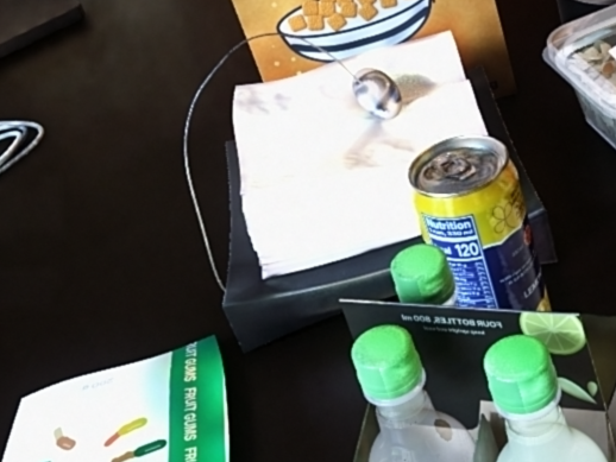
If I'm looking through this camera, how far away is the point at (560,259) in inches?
27.4 inches.
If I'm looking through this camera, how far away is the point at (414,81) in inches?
30.5 inches.
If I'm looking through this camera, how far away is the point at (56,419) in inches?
27.7 inches.
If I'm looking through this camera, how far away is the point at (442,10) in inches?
32.7 inches.
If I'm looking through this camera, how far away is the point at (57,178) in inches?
39.5 inches.
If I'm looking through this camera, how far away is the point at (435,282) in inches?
18.2 inches.
